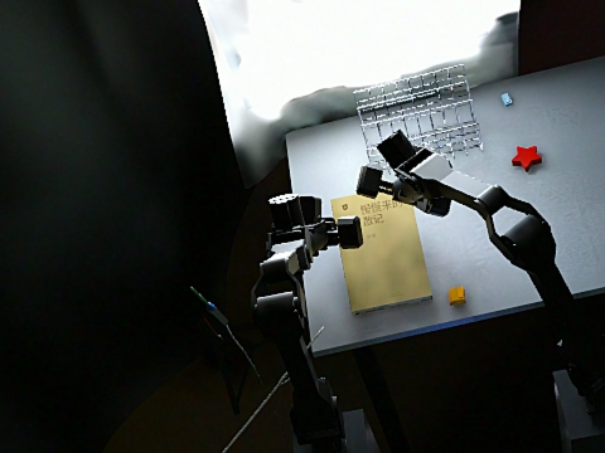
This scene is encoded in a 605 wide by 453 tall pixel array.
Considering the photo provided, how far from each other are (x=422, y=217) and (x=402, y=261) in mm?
163

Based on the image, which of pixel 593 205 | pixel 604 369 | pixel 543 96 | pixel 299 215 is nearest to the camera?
pixel 604 369

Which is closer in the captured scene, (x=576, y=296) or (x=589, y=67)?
(x=576, y=296)

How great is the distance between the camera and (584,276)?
2.161 metres

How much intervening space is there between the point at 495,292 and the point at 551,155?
360 mm

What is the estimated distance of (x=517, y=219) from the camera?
2278mm

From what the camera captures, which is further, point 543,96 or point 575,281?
point 543,96

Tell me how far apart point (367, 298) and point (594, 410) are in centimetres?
48.6

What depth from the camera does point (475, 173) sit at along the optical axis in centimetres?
237.6

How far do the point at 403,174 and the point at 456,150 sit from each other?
404 mm

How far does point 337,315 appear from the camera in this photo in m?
2.242

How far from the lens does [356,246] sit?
2.164 meters

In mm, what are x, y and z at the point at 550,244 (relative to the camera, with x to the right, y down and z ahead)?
(405, 30, 1822)

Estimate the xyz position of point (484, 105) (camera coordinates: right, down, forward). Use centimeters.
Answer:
(40.6, -27.1, 248.5)

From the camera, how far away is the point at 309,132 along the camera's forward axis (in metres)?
2.560

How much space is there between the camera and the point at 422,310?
86.67 inches

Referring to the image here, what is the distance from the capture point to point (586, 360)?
1.892 m
